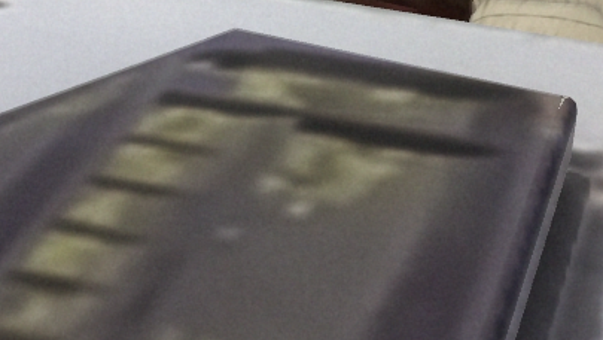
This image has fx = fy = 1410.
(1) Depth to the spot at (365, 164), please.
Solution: 24.1cm.
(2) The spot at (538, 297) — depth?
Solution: 23.7cm.
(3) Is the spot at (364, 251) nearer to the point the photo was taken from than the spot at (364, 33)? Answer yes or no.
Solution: Yes.
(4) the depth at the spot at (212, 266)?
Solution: 21.5cm.
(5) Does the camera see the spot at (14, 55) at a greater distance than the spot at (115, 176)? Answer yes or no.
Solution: Yes.
